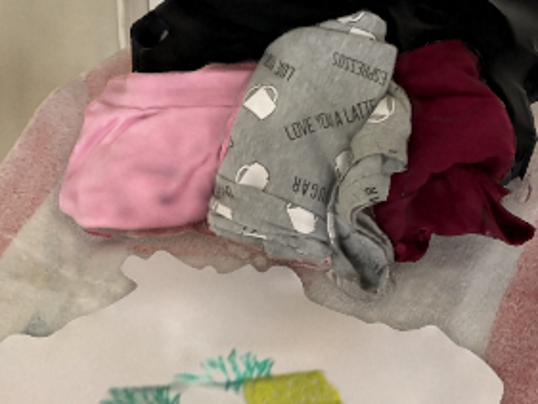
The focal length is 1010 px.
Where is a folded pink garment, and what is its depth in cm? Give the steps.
Position in the image: (154, 161)
Edge pixels: (134, 237), (171, 71)
Size in the image = sqrt((171 - 134)^2 + (237 - 71)^2) = 170 px
Physical size: about 16.2 cm
Depth = focal length * physical size / size in the image = 1010 * 16.2 / 170 = 96.2 cm
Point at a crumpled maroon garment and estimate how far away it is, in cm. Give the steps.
Position in the image: (437, 81)
Edge pixels: (417, 48), (457, 235)
Size in the image = sqrt((457 - 417)^2 + (235 - 48)^2) = 191 px
Physical size: about 17.4 cm
Depth = focal length * physical size / size in the image = 1010 * 17.4 / 191 = 92.0 cm
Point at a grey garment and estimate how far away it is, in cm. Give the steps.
Position in the image: (276, 180)
Edge pixels: (292, 260), (369, 11)
Size in the image = sqrt((369 - 292)^2 + (260 - 11)^2) = 261 px
Physical size: about 22.7 cm
Depth = focal length * physical size / size in the image = 1010 * 22.7 / 261 = 87.8 cm
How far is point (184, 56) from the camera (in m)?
0.978
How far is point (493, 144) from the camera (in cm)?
86.3
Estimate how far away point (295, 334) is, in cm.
90.0
